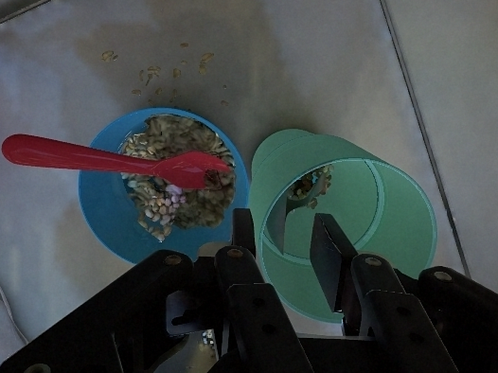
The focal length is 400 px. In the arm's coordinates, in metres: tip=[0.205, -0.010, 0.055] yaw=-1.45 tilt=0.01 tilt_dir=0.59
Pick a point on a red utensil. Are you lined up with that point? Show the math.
Red utensil: at (39, 154)
Going straight down, the gripper lands at: (273, 215)
Error right in the picture ≈ -0.142 m
Error up in the picture ≈ 0.000 m
Picture right, in the arm's axes = (cos(yaw), sin(yaw)) = (cos(-1.45), sin(-1.45)) = (0.121, -0.993)
Picture up, in the arm's axes = (-sin(yaw), cos(yaw)) = (0.993, 0.121)
Move = error right × picture right + error up × picture up = -0.142 × (0.121, -0.993) + 0.000 × (0.993, 0.121) = (-0.017, 0.141) m
New position = tip + move = (0.205, -0.010) + (-0.017, 0.141) = (0.188, 0.131) m
Length of the move = √((-0.017)² + 0.141²) = 0.142 m
Lined up (within 0.02 m)? 0.142 ≥ 0.02, so no
